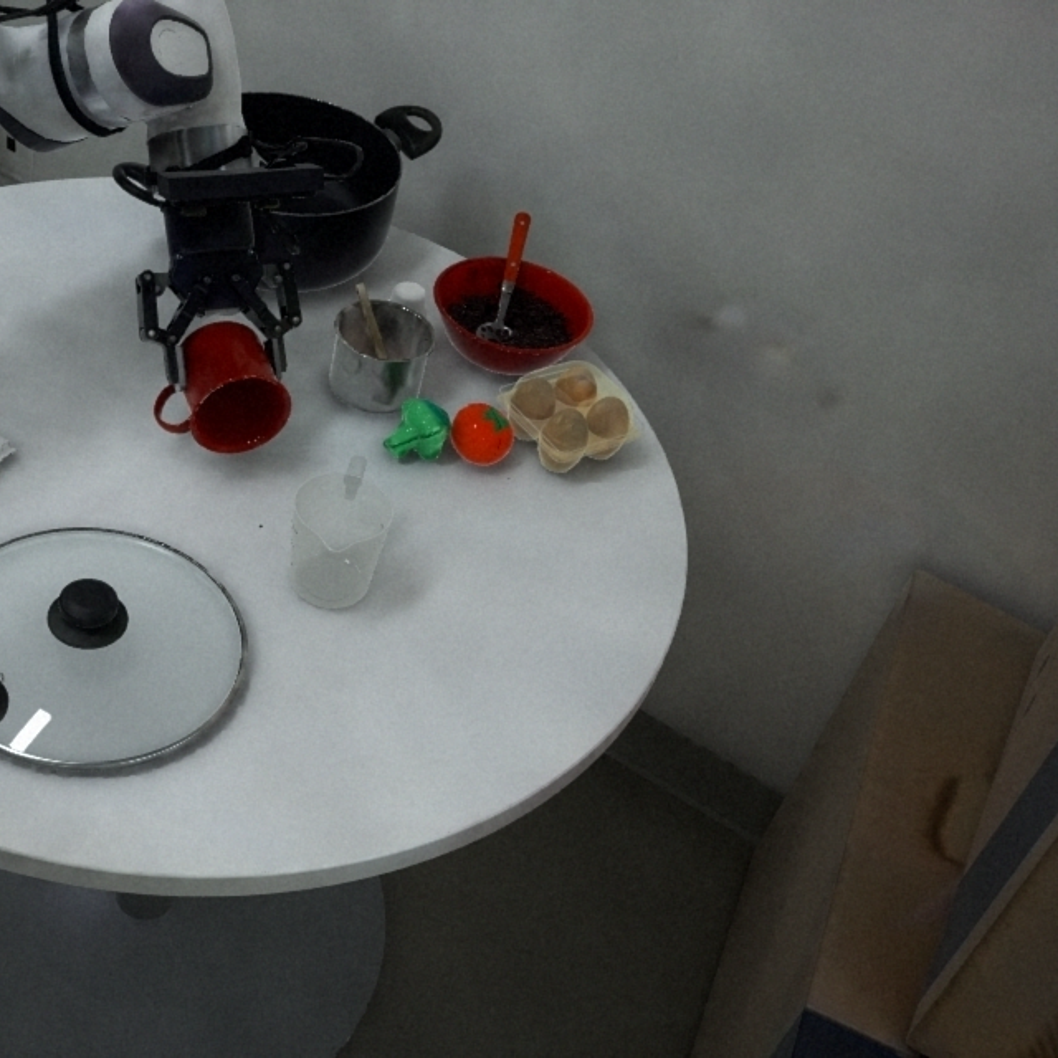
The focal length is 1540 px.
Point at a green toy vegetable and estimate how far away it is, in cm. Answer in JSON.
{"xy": [424, 435], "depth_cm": 139.6}
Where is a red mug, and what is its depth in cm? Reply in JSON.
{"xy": [219, 357], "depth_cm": 130.3}
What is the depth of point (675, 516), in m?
1.417
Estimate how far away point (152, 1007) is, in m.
1.783
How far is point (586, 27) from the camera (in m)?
1.650
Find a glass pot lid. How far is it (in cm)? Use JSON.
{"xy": [172, 653], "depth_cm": 117.5}
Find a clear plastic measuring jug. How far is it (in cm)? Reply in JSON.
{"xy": [343, 569], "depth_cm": 122.9}
